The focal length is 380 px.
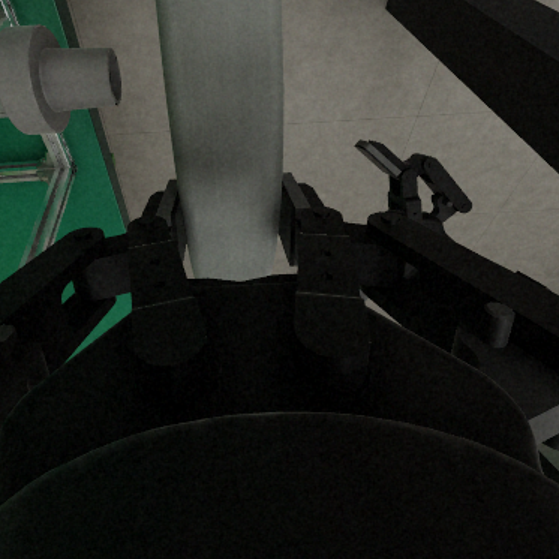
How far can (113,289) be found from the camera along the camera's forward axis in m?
0.112

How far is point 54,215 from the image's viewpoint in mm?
395

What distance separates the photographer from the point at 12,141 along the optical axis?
40.8cm

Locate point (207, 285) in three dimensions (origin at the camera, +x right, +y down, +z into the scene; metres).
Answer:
(-0.018, -0.001, 0.092)

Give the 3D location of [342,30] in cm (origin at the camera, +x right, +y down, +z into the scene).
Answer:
(19.9, -81.8, 112.7)

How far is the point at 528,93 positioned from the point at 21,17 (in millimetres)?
815

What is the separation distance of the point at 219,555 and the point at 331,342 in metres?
0.042

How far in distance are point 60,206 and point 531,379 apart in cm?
47.2

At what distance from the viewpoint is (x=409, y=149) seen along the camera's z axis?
1625 mm

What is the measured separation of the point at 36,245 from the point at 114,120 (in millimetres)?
1081

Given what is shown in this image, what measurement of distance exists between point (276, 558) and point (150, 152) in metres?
1.555

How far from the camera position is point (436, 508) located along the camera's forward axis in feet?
0.103

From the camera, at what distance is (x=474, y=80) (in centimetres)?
82.5

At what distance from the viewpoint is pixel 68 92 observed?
194 mm

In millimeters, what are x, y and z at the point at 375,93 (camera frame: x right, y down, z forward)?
(339, -707, 1358)

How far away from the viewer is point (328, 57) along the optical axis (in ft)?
3.929

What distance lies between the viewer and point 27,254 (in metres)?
0.365
